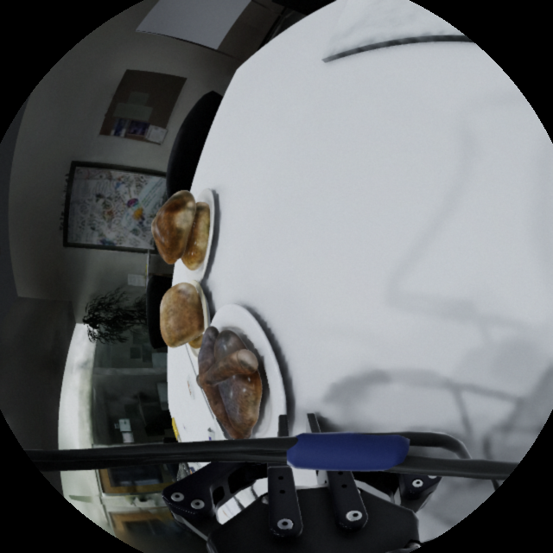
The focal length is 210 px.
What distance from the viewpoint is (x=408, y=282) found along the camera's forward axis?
0.097 m

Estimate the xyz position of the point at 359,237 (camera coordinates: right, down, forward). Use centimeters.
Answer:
(5.1, -2.4, 12.3)

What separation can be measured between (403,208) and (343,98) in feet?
0.387

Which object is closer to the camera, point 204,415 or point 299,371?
point 299,371

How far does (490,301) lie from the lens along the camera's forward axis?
0.197 feet

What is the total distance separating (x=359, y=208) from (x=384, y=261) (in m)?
0.038

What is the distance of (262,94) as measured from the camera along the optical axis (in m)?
0.244

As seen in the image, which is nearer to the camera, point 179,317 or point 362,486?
point 362,486

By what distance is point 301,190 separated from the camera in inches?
6.57

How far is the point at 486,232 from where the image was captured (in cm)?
6.2

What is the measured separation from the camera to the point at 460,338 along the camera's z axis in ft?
0.230

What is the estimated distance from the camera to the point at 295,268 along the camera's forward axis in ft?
0.553

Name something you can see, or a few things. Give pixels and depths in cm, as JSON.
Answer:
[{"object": "dark brown bread", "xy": [228, 382], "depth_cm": 18.9}, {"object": "white plate", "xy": [196, 275], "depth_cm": 37.6}, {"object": "large brown bread", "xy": [173, 238], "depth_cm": 29.0}, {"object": "golden bread roll", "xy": [174, 314], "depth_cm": 28.1}]

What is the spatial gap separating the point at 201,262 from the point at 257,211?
16.4cm

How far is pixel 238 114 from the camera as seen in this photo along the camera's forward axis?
0.312 m

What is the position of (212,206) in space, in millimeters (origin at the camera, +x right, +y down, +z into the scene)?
(-102, -110, 311)

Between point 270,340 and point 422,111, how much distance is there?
0.217 meters

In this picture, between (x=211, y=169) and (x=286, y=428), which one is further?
(x=211, y=169)
